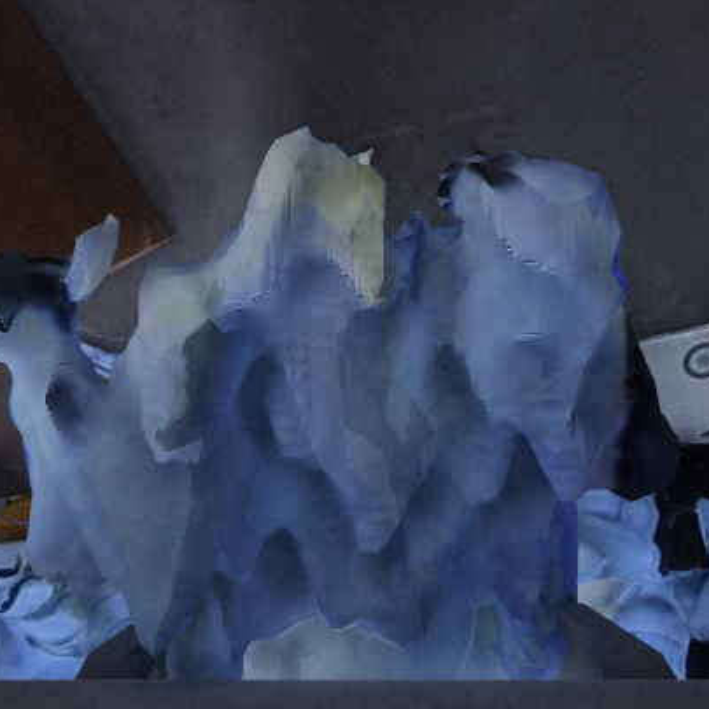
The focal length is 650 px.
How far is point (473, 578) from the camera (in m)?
0.14
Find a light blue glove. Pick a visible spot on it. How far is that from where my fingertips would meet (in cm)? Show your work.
Where the fingertips would meet: pixel (370, 583), depth: about 16.6 cm
Light blue glove: pixel (422, 499), depth: about 12.9 cm
Ahead = object depth - fingertip depth = 12.9 - 16.6 = -3.7 cm
Right of the fingertips: about 0.9 cm
Down from the fingertips: about -3.0 cm
Straight-line distance = sqrt(ahead^2 + right^2 + down^2) = sqrt((-3.7)^2 + 0.9^2 + (-3.0)^2) = 4.8 cm
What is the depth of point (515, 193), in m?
0.11
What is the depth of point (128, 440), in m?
0.12
